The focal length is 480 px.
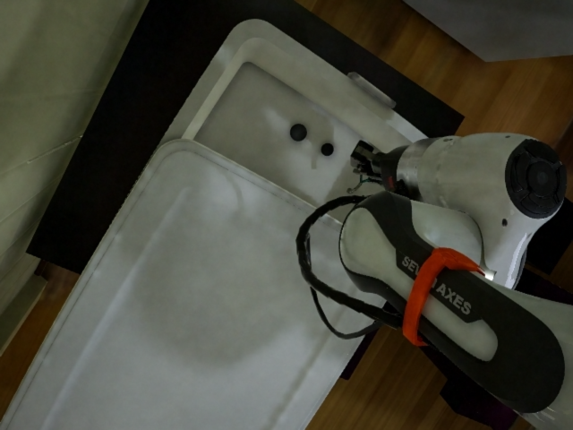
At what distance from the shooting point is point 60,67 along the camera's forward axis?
1.552 feet

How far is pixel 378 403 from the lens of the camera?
1531mm

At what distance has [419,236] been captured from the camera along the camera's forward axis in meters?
0.40

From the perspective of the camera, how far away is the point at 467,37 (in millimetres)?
1181

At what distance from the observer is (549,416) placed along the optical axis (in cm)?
28.5

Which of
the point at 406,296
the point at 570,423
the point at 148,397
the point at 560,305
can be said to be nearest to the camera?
the point at 570,423

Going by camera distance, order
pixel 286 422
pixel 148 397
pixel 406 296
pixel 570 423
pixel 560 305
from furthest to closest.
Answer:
pixel 286 422
pixel 148 397
pixel 406 296
pixel 560 305
pixel 570 423

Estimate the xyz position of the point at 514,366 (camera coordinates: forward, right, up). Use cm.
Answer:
(29.1, 13.9, -9.2)

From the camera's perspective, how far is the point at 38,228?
0.75 metres

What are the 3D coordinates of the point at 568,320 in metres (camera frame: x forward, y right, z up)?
(0.293, 0.173, -0.065)

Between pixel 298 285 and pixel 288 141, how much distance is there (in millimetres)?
242

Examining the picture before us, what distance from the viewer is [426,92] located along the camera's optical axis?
824mm

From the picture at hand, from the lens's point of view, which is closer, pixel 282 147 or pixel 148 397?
pixel 148 397

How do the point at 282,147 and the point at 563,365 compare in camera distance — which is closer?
the point at 563,365

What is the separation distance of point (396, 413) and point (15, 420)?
47.56 inches

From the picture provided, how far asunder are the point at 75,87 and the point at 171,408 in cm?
47.6

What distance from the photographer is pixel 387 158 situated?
618 mm

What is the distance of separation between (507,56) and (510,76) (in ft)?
0.63

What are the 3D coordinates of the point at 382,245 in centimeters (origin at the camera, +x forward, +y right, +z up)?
(41.7, 8.4, -2.6)

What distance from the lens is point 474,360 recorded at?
31.6 centimetres

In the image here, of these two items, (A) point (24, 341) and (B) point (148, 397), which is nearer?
(B) point (148, 397)

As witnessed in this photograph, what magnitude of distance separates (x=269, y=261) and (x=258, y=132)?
8.68 inches

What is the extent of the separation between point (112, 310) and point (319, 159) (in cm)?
40.2
